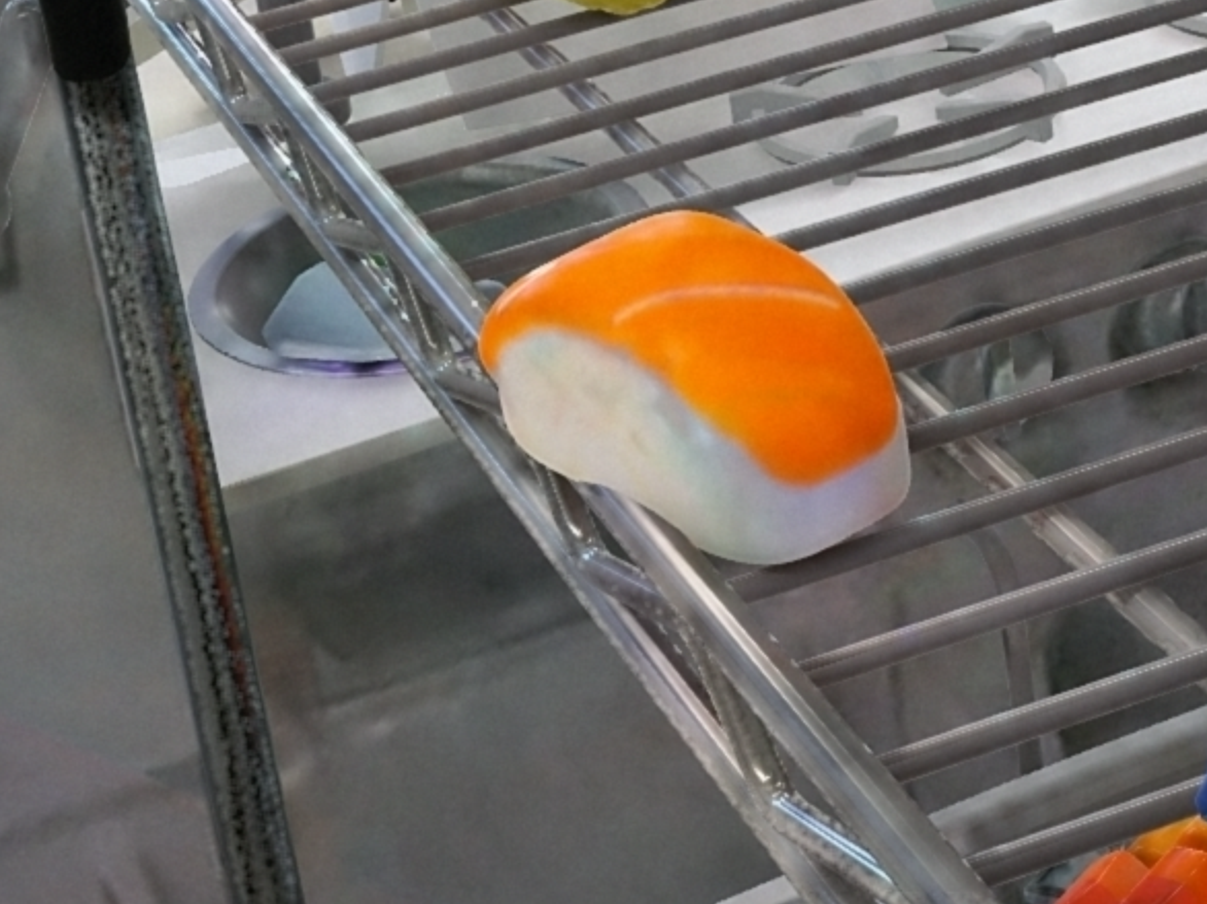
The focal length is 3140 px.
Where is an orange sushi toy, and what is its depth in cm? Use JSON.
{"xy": [738, 390], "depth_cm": 36.1}
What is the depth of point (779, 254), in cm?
37.7
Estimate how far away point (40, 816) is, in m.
1.00
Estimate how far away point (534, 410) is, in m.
0.39
